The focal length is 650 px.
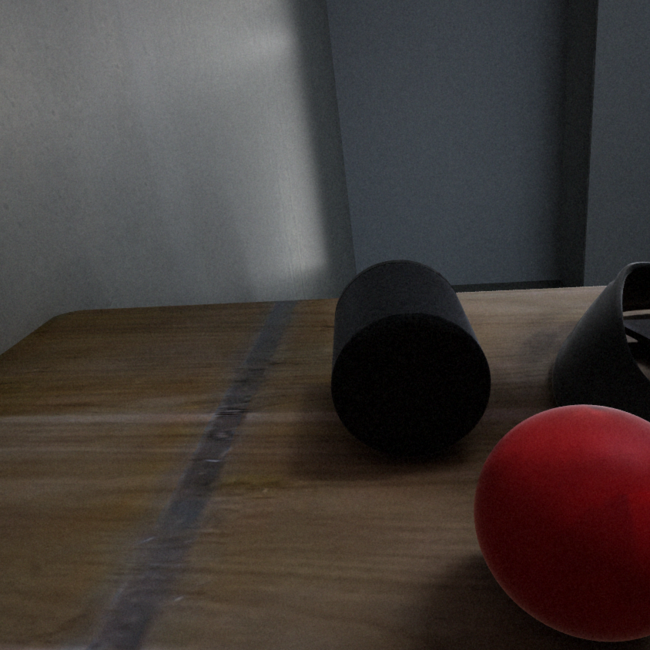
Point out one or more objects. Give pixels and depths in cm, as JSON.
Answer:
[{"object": "red ball", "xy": [640, 521], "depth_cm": 18.8}, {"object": "black cylinder", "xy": [399, 335], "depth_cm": 30.9}]

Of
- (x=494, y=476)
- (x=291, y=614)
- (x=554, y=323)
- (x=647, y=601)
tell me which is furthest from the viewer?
(x=554, y=323)

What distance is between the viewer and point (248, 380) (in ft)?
1.448

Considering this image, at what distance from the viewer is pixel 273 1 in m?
1.721

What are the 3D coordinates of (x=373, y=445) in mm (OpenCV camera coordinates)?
(25, 61, 332)

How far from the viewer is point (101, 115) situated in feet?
2.395

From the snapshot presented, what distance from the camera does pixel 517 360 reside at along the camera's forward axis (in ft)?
1.419

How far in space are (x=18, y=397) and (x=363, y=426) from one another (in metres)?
0.263

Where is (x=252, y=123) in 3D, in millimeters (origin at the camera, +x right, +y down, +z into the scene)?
(-156, -436, 1410)

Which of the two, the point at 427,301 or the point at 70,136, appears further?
the point at 70,136

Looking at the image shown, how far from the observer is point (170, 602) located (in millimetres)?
259

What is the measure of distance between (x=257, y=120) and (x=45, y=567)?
1.296 meters

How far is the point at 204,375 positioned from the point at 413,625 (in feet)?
0.847

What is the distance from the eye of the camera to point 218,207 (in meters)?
1.128

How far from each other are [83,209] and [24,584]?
1.571 feet

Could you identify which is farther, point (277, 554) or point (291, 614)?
point (277, 554)

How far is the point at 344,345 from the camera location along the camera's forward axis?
1.045 ft

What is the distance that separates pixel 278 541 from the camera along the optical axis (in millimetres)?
288
